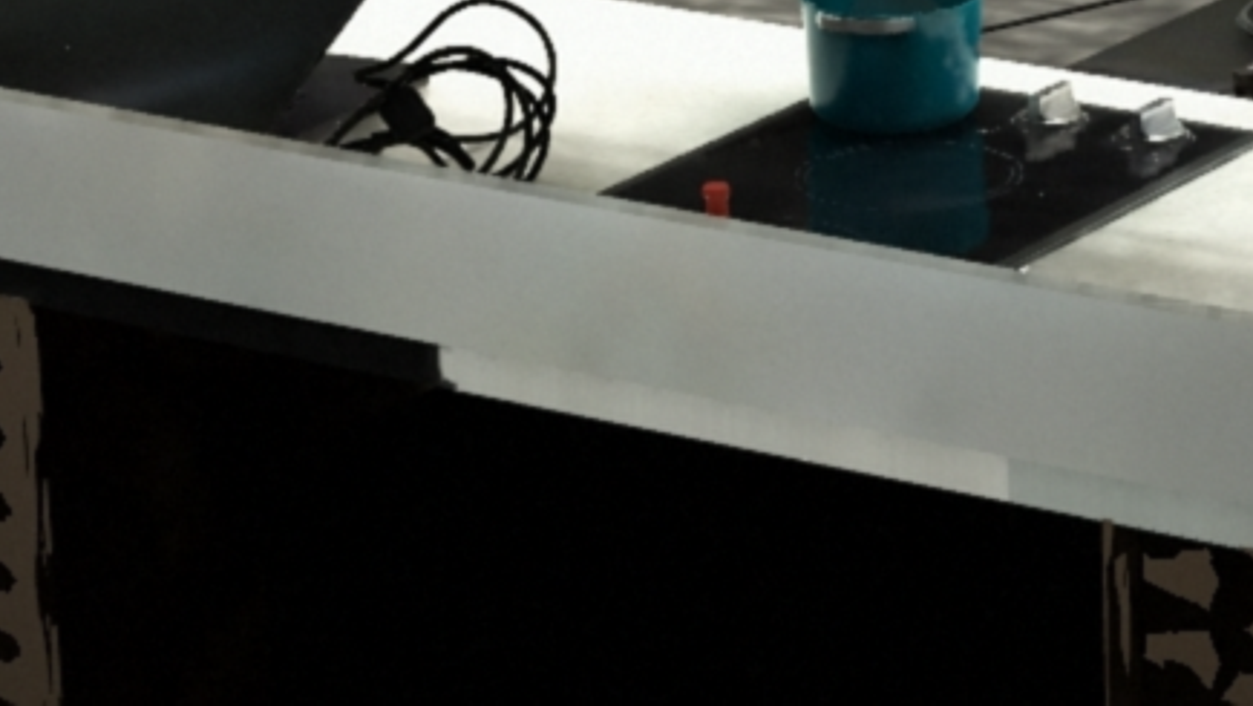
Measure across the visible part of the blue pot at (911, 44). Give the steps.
Actual size ≈ 11.0 cm
Edges: (804, 46), (978, 46)
Apparent size = 978 − 804 = 174 px
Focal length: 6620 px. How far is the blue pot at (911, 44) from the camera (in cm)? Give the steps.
Depth = focal length × actual size ÷ apparent size = 6620 × 11.0 ÷ 174 = 418.5 cm
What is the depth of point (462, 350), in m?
3.824
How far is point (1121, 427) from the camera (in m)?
3.558
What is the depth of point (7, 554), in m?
4.080
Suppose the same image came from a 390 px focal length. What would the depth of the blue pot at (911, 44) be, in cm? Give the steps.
Depth = focal length × actual size ÷ apparent size = 390 × 11.0 ÷ 174 = 24.7 cm
